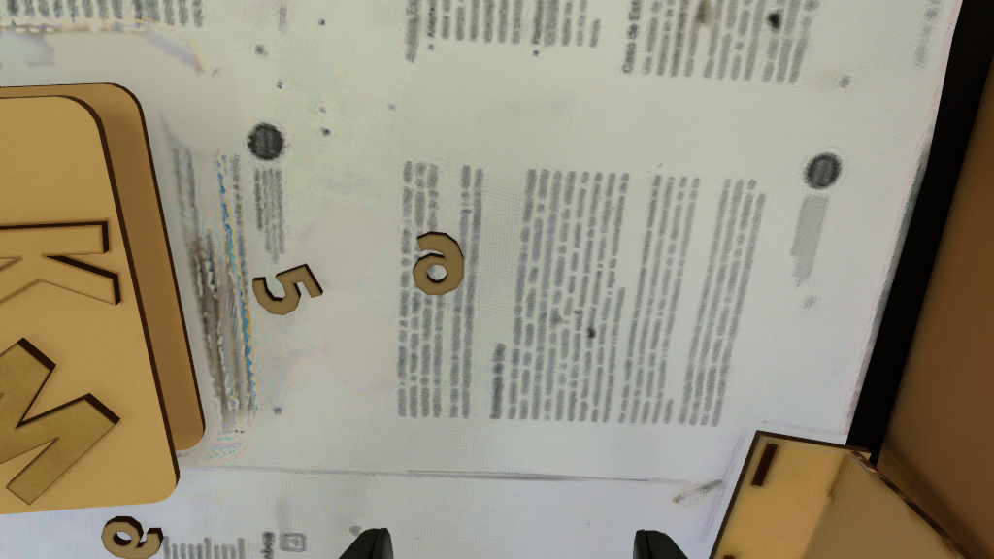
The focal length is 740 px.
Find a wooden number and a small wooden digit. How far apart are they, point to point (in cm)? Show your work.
Wooden number: pixel (295, 273), depth: about 19.0 cm
Small wooden digit: pixel (118, 543), depth: about 21.8 cm
Gap in the image plane: about 9.9 cm
Depth gap = 21.8 - 19.0 = 2.8 cm
Distance = sqrt(gap in the image plane^2 + depth gap^2) = sqrt(9.9^2 + 2.8^2) = 10.3 cm
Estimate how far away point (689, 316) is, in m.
0.202
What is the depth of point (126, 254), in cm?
16.3
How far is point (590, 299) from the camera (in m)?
0.199
